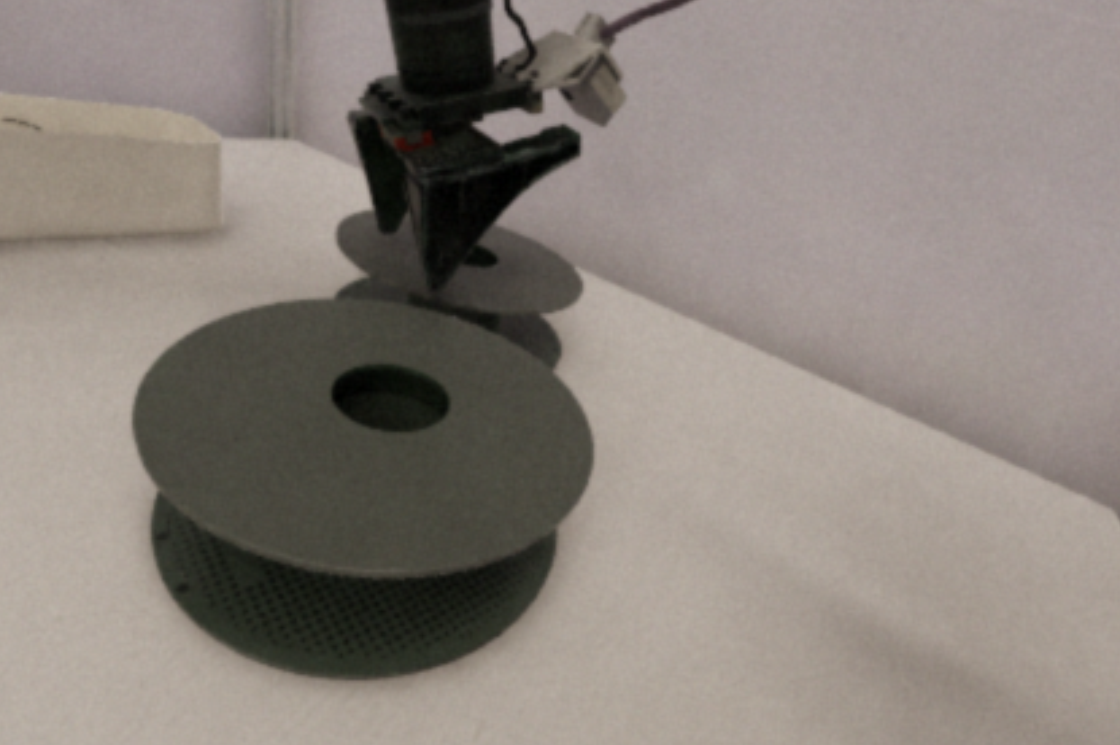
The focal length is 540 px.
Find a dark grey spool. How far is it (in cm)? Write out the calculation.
Pixel: (379, 468)
Edges: (159, 489), (585, 489)
Size in the image = 585 - 159 = 426 px
Physical size ≈ 15.8 cm
Depth = focal length * physical size / size in the image = 540 * 15.8 / 426 = 20.0 cm
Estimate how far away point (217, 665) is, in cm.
20.5
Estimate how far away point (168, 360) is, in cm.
23.6
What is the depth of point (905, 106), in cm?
52.2
